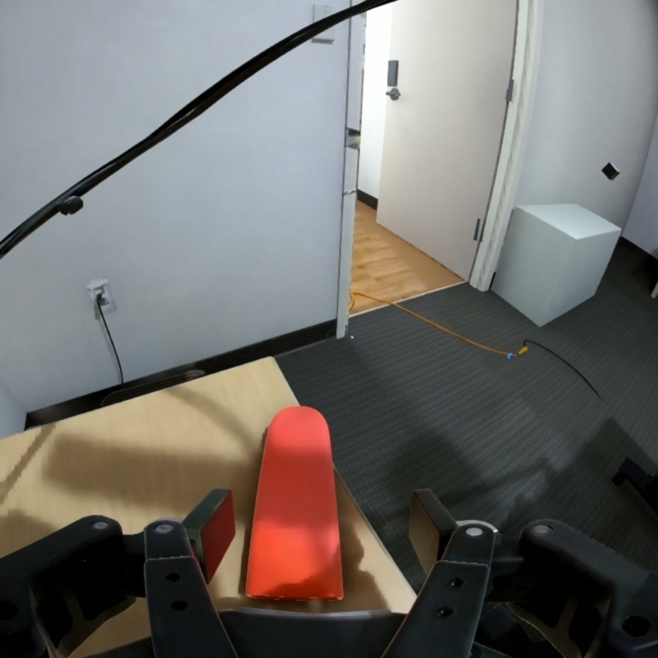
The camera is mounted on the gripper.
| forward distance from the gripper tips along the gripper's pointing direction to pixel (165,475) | 5.1 cm. |
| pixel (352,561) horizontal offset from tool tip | 1.5 cm to the right. |
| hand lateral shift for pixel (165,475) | 9.3 cm to the left. |
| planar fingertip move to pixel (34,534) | 17.5 cm to the left and 5.2 cm down. |
